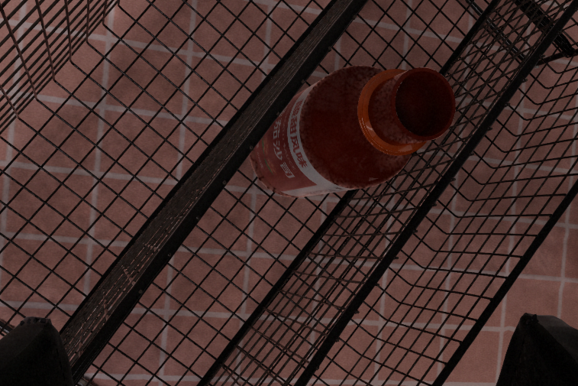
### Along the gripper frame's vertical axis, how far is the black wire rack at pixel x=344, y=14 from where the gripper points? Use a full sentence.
Measured in the wrist cam image, the black wire rack's vertical distance from the end effector's aim line is 1.4 inches up.

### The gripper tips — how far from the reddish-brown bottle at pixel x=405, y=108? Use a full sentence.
The reddish-brown bottle at pixel x=405, y=108 sits 5.7 inches from the gripper's fingertips.

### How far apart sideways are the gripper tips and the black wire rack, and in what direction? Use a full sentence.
The sideways correction needed to align the end effector with the black wire rack is 0.8 inches to the right.

